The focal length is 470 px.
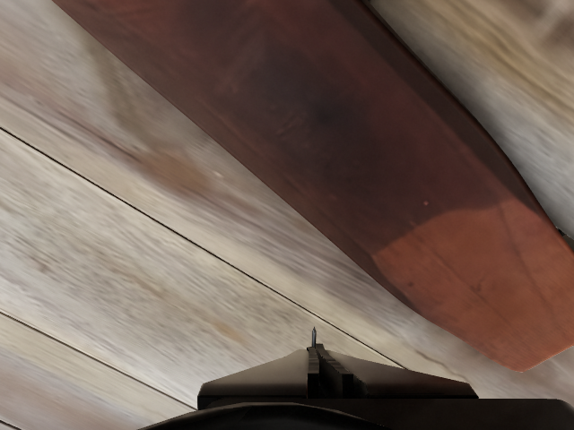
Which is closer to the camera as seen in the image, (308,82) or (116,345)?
(308,82)

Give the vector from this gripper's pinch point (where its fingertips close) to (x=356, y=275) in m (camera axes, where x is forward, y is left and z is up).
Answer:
(0.002, -0.016, 0.031)

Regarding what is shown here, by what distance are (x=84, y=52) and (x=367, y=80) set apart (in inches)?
3.25

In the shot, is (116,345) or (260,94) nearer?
(260,94)

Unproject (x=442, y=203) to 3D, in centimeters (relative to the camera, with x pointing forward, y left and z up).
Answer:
(13.1, -4.4, 0.3)

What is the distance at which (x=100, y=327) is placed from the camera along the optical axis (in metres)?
0.18

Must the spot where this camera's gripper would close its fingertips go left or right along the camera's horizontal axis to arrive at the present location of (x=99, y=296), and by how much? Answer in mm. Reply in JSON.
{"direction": "left", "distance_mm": 80}

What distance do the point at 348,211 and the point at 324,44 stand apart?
0.151ft

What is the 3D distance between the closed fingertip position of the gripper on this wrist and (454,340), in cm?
5.7

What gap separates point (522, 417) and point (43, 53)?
0.15 m

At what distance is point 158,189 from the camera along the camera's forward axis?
15.4 centimetres

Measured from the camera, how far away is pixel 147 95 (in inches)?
5.55

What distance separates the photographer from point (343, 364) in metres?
0.12

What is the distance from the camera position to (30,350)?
7.34 inches

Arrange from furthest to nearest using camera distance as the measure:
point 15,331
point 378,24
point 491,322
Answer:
point 15,331
point 491,322
point 378,24

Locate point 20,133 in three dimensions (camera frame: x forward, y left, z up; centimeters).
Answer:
(14.7, 8.4, 2.6)

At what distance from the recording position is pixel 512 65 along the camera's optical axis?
135mm

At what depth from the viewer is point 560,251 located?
14.1 cm

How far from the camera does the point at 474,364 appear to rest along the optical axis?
18.4 centimetres

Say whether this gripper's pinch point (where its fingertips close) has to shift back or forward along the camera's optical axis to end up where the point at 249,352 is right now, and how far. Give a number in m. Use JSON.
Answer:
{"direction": "forward", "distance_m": 0.019}

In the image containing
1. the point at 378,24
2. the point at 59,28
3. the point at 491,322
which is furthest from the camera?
the point at 491,322

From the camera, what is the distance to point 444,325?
15.4cm

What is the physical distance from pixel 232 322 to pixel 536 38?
0.14 metres

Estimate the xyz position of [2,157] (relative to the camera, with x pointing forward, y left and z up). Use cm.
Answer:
(15.1, 9.2, 1.9)

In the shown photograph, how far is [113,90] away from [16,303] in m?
0.09

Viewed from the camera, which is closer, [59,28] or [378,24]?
[378,24]

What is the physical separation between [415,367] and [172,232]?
0.11 meters
